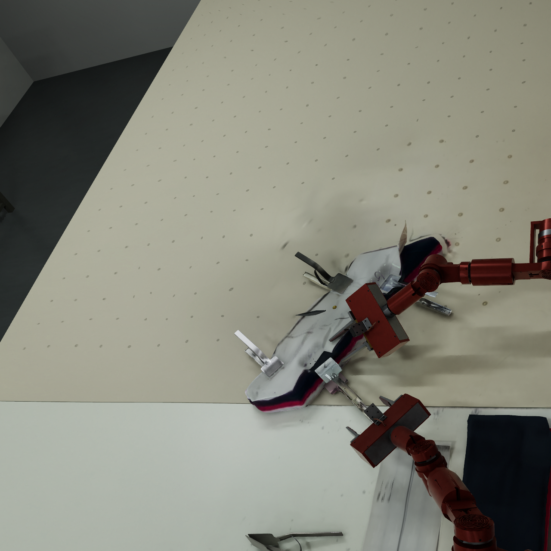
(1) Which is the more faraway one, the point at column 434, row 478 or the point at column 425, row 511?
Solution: point at column 425, row 511
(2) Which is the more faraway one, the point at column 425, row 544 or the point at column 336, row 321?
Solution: point at column 336, row 321
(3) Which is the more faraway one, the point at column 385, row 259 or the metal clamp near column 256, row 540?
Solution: point at column 385, row 259
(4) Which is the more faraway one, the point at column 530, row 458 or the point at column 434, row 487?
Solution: point at column 530, row 458
